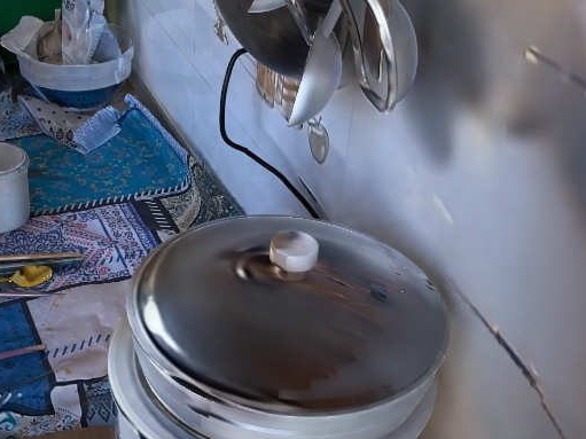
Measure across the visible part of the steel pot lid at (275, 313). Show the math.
True size ≈ 23.9 cm
Edges: (133, 313), (444, 313)
Apparent size = 444 - 133 = 311 px
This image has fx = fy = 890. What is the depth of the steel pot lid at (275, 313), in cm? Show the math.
Distance = focal length · true size / apparent size = 890 · 23.9 / 311 = 68.4 cm
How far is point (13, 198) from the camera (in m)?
1.190
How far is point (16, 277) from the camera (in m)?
1.115
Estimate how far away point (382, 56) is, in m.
0.626
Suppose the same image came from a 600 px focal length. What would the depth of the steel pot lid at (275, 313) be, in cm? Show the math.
Distance = focal length · true size / apparent size = 600 · 23.9 / 311 = 46.1 cm
